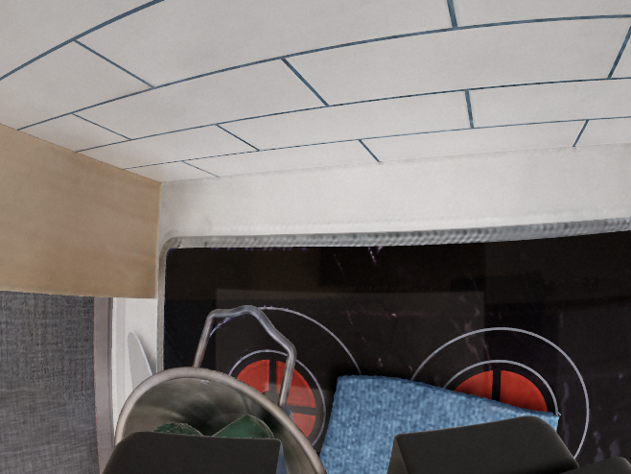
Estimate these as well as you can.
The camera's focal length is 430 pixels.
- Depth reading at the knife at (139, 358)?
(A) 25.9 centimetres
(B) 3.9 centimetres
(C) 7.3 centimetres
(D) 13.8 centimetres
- A
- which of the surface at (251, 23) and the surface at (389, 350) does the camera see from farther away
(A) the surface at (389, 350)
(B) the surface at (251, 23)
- A
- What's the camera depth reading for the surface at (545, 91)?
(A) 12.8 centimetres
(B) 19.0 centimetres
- A
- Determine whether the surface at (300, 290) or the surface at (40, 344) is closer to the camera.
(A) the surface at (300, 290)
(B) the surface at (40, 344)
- A
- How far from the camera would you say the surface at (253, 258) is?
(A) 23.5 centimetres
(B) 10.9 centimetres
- A
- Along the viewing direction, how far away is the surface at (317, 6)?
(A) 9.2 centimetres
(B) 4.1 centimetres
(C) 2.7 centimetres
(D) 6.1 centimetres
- A
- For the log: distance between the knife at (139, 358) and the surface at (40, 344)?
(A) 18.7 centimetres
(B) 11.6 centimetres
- B
